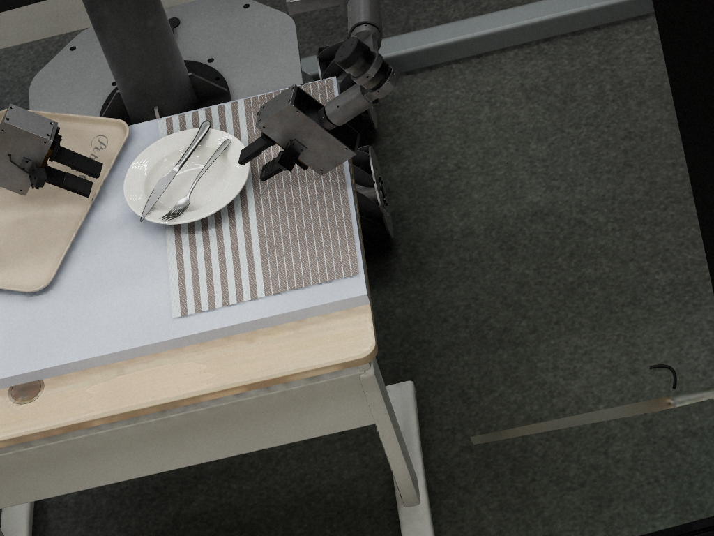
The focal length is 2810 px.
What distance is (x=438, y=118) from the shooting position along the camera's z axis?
548.5 centimetres

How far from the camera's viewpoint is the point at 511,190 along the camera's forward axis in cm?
531.1

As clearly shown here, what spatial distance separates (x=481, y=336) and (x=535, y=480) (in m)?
0.36

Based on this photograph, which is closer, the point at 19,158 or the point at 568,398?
the point at 19,158

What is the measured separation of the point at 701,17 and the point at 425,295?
226.5cm

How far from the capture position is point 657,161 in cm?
527.4

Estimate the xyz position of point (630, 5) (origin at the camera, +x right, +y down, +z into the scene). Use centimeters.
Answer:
(53.7, -51.5, 551.8)

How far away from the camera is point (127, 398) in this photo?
4.30 m

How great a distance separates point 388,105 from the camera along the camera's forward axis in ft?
18.18

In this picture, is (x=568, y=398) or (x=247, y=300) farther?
(x=568, y=398)

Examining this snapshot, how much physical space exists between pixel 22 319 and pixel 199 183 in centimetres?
36.0

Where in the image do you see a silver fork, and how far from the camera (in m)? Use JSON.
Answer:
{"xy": [183, 204], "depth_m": 4.474}

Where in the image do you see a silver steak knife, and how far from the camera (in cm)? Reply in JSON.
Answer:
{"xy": [206, 128], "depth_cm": 456.3}

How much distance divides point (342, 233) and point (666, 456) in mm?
784

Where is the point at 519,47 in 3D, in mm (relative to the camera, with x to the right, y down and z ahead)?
(321, -437, 5568)

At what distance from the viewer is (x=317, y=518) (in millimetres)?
4889

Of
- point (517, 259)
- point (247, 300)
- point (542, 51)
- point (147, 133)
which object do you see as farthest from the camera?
point (542, 51)

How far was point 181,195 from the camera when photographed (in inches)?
177.84

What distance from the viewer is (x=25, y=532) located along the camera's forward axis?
491.6 cm
